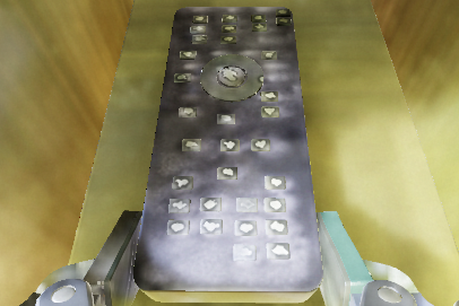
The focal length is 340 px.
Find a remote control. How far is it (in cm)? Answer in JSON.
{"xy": [235, 197], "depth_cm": 11.6}
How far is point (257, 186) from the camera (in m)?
0.118
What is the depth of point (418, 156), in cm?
16.7
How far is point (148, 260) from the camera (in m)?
0.105
